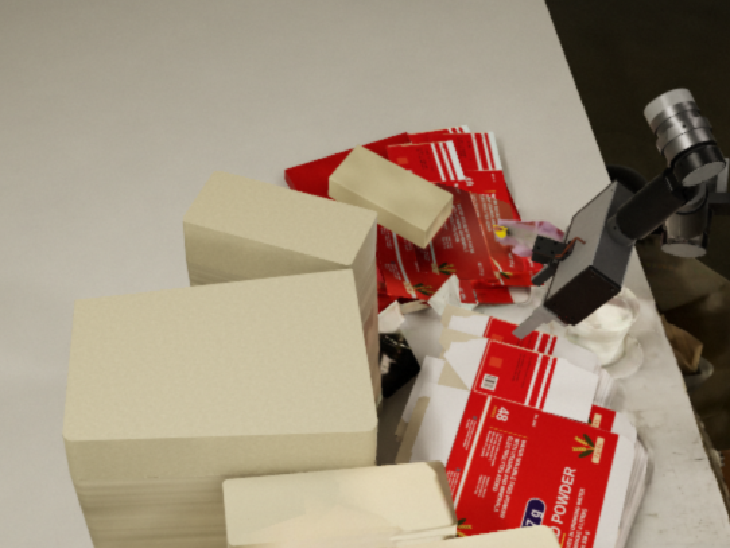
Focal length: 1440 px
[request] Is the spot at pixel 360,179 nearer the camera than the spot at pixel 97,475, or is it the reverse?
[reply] spot at pixel 97,475
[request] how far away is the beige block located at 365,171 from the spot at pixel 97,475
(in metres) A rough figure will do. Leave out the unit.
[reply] 0.8
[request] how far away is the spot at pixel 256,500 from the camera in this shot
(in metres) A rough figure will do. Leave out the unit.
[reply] 1.4
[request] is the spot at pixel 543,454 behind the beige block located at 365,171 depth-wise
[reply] No
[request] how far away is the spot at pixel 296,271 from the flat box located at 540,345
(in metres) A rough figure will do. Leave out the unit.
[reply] 0.4
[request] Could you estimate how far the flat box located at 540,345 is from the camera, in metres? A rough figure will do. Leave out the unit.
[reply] 1.8
